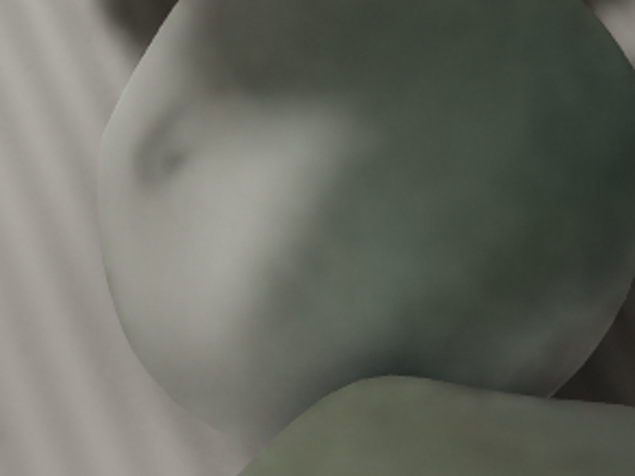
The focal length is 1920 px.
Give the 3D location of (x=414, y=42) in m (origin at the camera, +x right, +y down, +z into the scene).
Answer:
(0.009, -0.018, 0.178)

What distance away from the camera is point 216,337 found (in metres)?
0.175

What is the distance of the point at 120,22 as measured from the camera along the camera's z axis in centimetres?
24.2

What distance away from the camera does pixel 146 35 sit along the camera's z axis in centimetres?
24.1

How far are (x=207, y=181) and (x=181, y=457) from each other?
0.129ft

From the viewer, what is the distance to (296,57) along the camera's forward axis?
177 mm

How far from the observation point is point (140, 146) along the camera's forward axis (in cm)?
18.1

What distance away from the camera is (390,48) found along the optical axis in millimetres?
177

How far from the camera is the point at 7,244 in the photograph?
0.714ft

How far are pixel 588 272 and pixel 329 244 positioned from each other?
2.6cm

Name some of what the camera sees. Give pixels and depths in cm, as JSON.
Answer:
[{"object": "white cotton ball", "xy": [405, 224], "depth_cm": 17.0}]

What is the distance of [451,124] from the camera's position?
0.174m

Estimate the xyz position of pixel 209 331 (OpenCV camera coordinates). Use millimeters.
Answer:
(-10, 9, 176)
